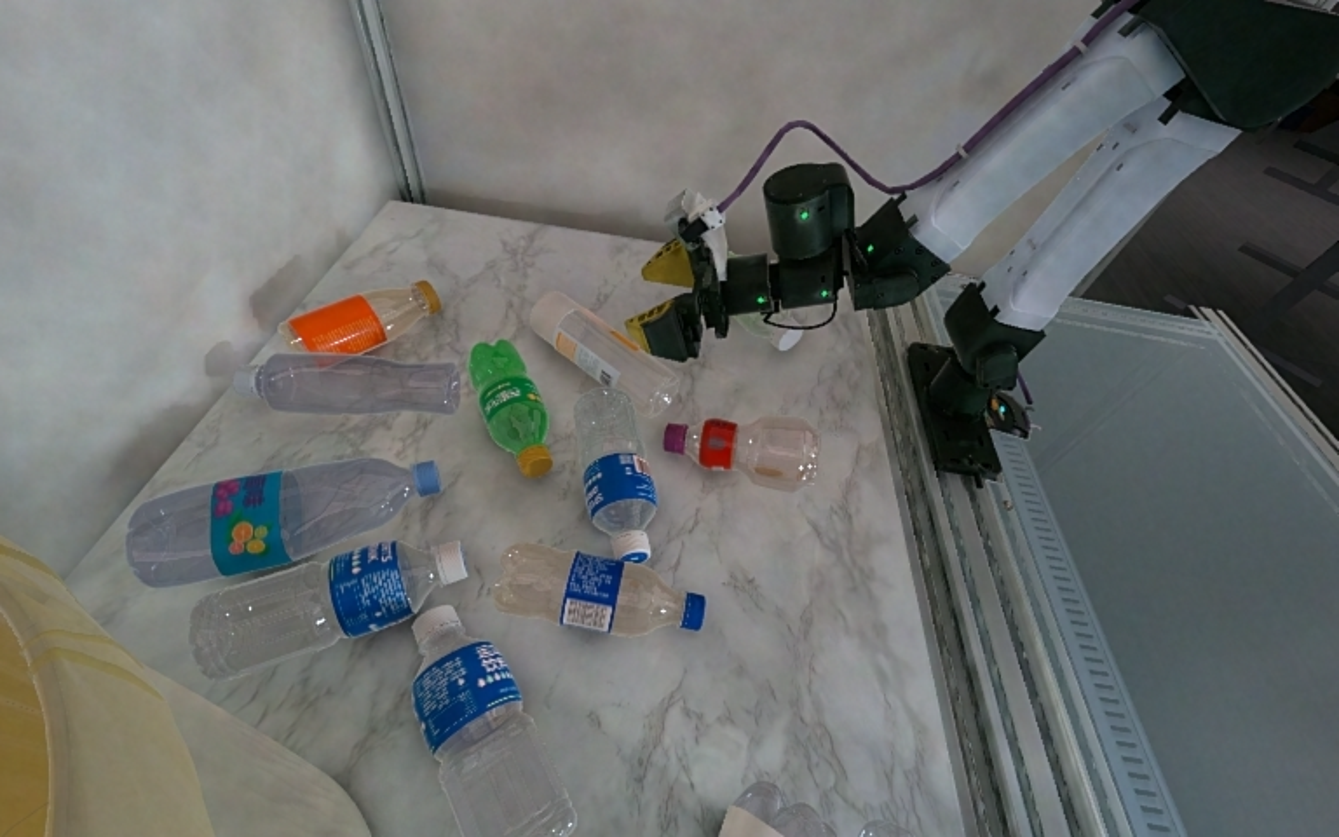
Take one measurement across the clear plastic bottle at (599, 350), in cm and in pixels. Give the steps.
Physical size: about 15.2 cm
Endpoints: (559, 321), (671, 403)
Size in the image = sqrt((671 - 559)^2 + (403 - 321)^2) = 139 px
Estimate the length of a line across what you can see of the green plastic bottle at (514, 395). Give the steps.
Physical size: about 5.7 cm
Endpoints: (481, 409), (536, 386)
Size in the image = sqrt((536 - 481)^2 + (409 - 386)^2) = 60 px
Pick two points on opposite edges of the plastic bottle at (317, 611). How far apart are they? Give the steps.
Physical size: about 6.2 cm
Endpoints: (303, 564), (328, 646)
Size in the image = sqrt((328 - 303)^2 + (646 - 564)^2) = 86 px
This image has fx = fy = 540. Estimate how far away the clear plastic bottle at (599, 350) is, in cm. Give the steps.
Distance = focal length * physical size / size in the image = 540 * 15.2 / 139 = 59.1 cm
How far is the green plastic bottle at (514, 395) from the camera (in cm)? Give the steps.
Distance = focal length * physical size / size in the image = 540 * 5.7 / 60 = 51.3 cm
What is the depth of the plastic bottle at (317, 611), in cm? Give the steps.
Distance = focal length * physical size / size in the image = 540 * 6.2 / 86 = 38.9 cm
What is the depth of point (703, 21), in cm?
65.6
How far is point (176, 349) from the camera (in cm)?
49.2
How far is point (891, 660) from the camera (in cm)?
45.9
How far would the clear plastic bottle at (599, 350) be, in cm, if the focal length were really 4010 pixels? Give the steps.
Distance = focal length * physical size / size in the image = 4010 * 15.2 / 139 = 438.5 cm
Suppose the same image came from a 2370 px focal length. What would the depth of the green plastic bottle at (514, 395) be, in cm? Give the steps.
Distance = focal length * physical size / size in the image = 2370 * 5.7 / 60 = 225.2 cm
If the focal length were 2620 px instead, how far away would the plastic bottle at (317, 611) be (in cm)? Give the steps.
Distance = focal length * physical size / size in the image = 2620 * 6.2 / 86 = 188.9 cm
